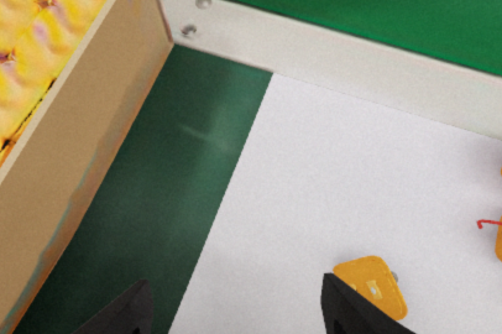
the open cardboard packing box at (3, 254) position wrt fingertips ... 4 inches to the left, 0 inches up and 1 inch forward
